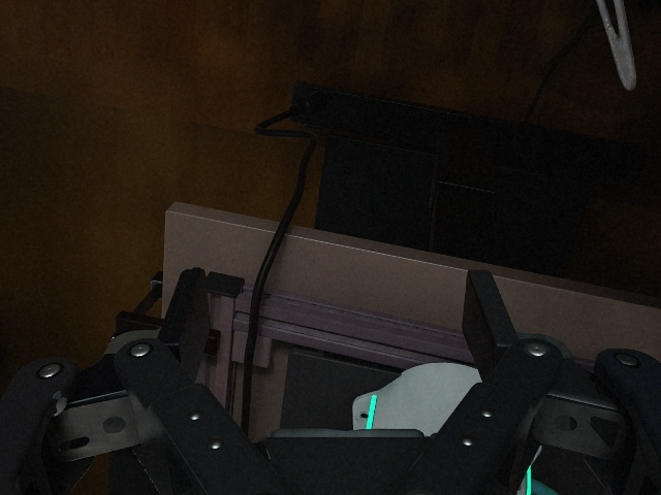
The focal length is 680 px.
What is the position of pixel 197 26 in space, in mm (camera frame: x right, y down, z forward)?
(-258, -430, 1317)

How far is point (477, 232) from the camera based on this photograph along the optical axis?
79.4 cm

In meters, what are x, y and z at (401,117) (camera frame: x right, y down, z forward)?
(0.126, -0.233, 1.208)

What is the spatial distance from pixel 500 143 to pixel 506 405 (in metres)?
1.12

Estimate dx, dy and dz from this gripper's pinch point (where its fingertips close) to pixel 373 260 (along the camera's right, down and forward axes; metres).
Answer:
(0.039, 0.002, 0.448)

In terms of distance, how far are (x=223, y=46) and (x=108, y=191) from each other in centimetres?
43.2

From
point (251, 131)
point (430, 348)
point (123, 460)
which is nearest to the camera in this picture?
point (430, 348)

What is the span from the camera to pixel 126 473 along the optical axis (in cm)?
75.5

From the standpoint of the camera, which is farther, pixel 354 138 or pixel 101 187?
pixel 101 187

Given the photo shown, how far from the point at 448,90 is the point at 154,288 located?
777 mm

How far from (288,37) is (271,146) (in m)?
0.22

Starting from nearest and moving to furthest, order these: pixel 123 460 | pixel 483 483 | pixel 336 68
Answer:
pixel 483 483 < pixel 123 460 < pixel 336 68

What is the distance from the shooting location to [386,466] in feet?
0.42

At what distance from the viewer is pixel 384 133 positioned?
122.7 centimetres

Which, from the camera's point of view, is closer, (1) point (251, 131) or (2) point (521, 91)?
(2) point (521, 91)

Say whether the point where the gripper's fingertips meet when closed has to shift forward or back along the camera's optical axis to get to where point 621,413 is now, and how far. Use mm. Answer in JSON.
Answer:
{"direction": "back", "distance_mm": 61}

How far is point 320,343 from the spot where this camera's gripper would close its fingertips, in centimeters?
46.7

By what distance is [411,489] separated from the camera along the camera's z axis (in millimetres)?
114

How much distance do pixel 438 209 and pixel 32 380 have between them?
72.4cm

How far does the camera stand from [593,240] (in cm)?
136.7

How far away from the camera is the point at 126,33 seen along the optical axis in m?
1.35

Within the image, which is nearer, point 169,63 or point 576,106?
point 576,106

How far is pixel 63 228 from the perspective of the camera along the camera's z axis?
5.169 feet

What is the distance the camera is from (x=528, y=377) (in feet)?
0.48

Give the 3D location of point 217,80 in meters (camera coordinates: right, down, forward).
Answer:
(-0.226, -0.334, 1.358)

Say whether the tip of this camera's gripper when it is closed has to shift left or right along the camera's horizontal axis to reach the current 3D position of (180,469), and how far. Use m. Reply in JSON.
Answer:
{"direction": "left", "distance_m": 0.033}

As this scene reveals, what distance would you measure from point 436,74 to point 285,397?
2.615ft
